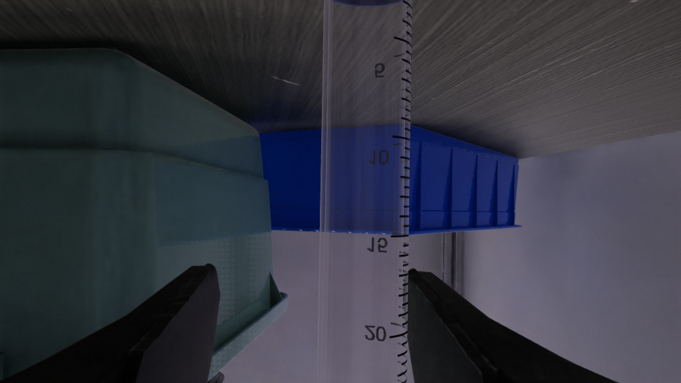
Relative to the end effector, point [530, 89] falls on the right.
Relative to the end effector, the clear graduated cylinder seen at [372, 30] falls on the right.
Relative to the end effector, point [426, 6] falls on the right.
The distance from the fingertips to point [313, 191] is 35.8 centimeters.
The forward offset of the clear graduated cylinder from the gripper's fingertips along the approach axis is 2.5 centimeters.
